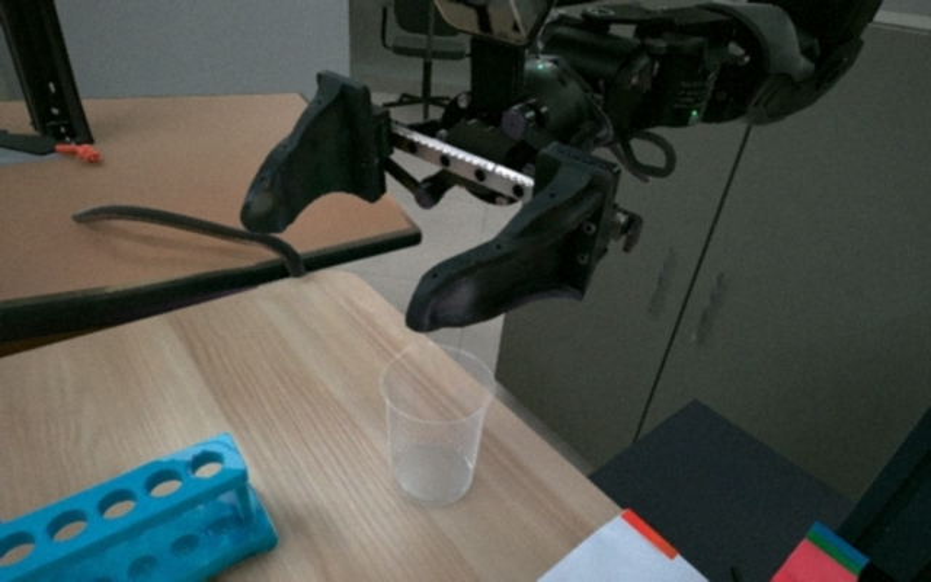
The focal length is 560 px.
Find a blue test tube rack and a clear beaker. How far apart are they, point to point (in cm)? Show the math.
Blue test tube rack: pixel (166, 547), depth ≈ 33.4 cm
Clear beaker: pixel (426, 428), depth ≈ 34.4 cm
Offset across the image ≈ 16.9 cm
Depth offset = 34.4 - 33.4 = 1.0 cm
Distance = √(offset across the image² + depth offset²) = √(16.9² + 1.0²) = 16.9 cm
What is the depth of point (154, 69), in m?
1.652
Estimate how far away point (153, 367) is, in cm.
48.6
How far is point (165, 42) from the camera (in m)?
1.636
